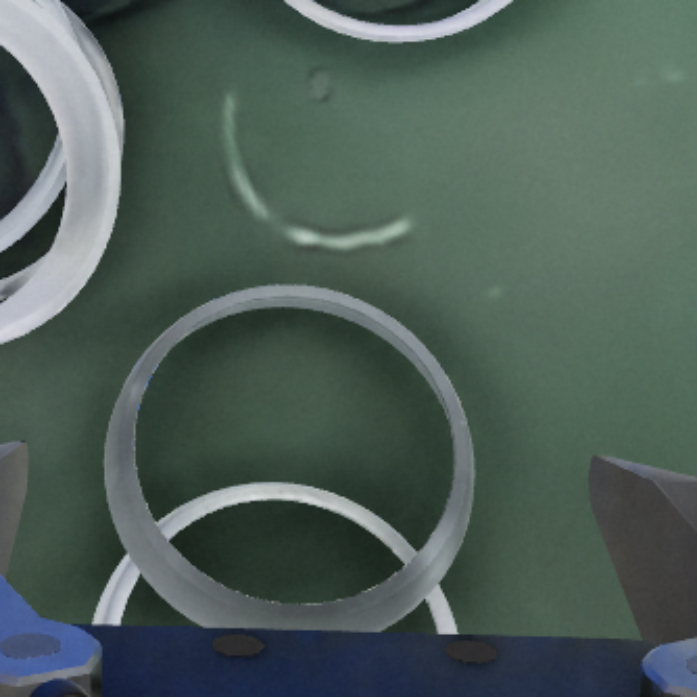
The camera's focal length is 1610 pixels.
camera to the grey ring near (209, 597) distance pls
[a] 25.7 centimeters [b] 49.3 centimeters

[a]

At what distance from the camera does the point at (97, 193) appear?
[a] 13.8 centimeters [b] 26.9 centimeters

[b]

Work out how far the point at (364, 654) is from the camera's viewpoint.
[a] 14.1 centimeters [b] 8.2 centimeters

[a]

